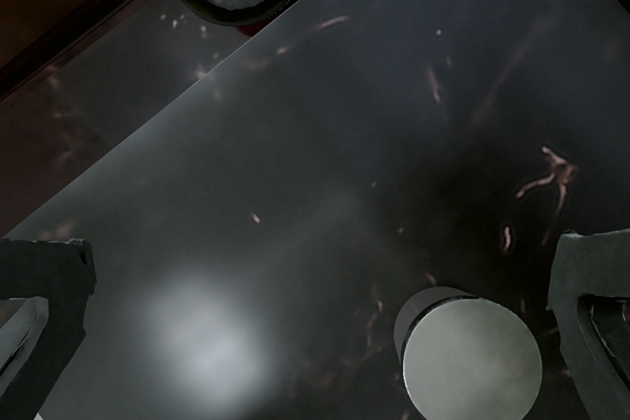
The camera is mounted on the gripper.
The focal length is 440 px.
The along-axis distance from the fingertips to the point at (215, 158) works out to 29.9 cm.
Reaching the point at (426, 107) means the fingers travel 7.0 cm to the right, 1.3 cm up and 30.8 cm forward.
The arm's lateral step to align the jaws with the point at (463, 170) is 10.0 cm to the right.
In the left-right direction, the point at (215, 158) is displaced from the claw by 11.2 cm to the left.
